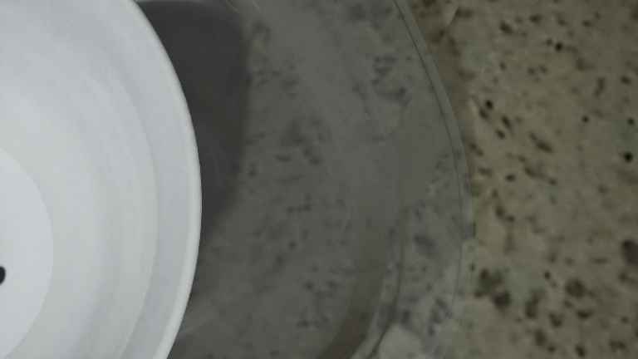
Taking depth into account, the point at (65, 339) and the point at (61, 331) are 3mm apart.
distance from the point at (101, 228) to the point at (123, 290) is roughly 23mm
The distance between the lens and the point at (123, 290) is 311mm.
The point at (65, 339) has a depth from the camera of 325mm.
